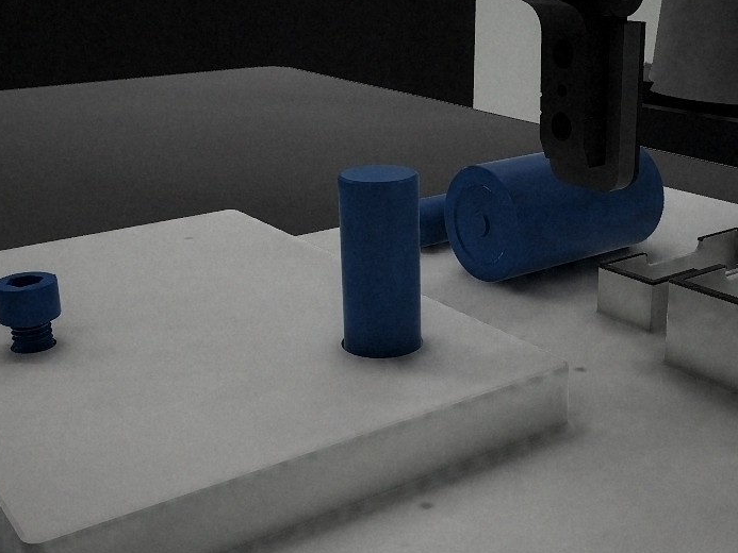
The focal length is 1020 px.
the small blue fastener at 22,301 distance from lens	0.207 meters
true distance the spot at pixel 39,429 to the spot at pixel 372,104	0.467 meters
depth reading for the blue peg at 384,255	0.198 meters
the spot at pixel 372,104 or the spot at pixel 280,406 in front	the spot at pixel 280,406
sensor-to-spot at pixel 39,429 distance	0.180 meters
camera-to-spot at pixel 280,181 distance	0.438 meters
camera depth of the spot at pixel 618,181	0.224 meters
the spot at pixel 280,406 distance from the spot at pixel 280,181	0.262 meters
